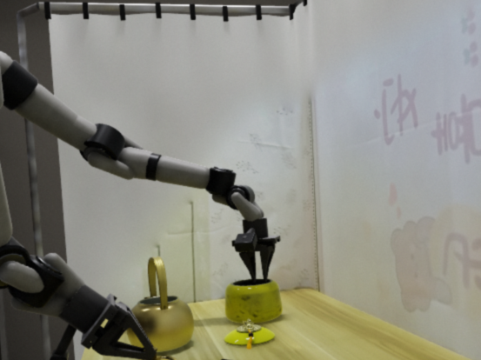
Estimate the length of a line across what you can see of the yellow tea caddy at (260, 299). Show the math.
Physical size ~ 12.5 cm
Edge pixels: (225, 301), (280, 299)
Apparent size = sqrt((280 - 225)**2 + (301 - 299)**2) = 55 px
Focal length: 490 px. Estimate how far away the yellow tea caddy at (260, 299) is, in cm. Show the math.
Depth = focal length * physical size / apparent size = 490 * 12.5 / 55 = 111.4 cm
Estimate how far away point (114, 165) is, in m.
1.108
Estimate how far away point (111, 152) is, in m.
1.096
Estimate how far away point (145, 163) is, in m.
1.126
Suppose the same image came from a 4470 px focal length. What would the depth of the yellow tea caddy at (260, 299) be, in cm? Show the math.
Depth = focal length * physical size / apparent size = 4470 * 12.5 / 55 = 1015.9 cm
